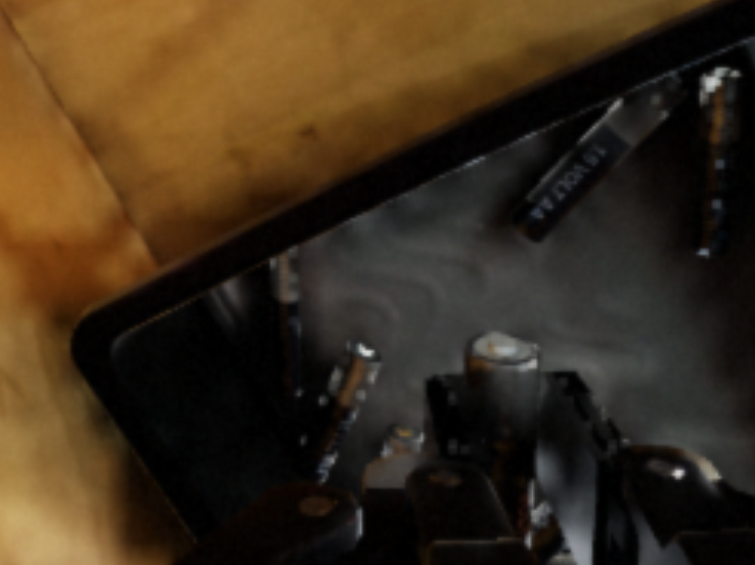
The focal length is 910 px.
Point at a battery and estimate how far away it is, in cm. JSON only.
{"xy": [719, 173], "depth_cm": 20.8}
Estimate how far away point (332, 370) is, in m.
0.245
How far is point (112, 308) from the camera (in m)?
0.192
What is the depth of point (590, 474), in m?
0.135
